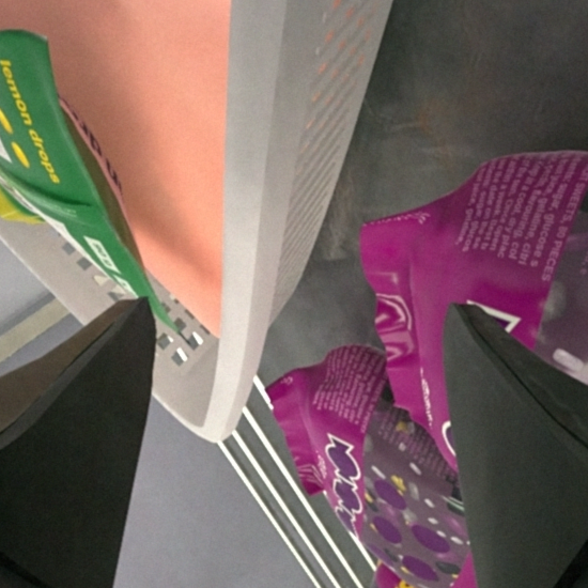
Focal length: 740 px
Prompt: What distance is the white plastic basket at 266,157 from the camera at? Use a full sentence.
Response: The white plastic basket at 266,157 lies at roughly 0.15m from the camera.

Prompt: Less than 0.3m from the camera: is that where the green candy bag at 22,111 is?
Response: yes

